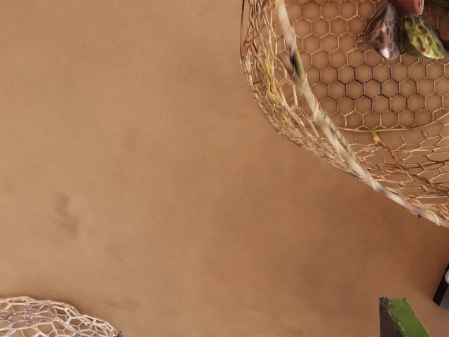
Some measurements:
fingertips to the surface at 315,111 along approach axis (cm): 20.6
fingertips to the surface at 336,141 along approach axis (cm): 20.2
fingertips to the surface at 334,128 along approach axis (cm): 24.3
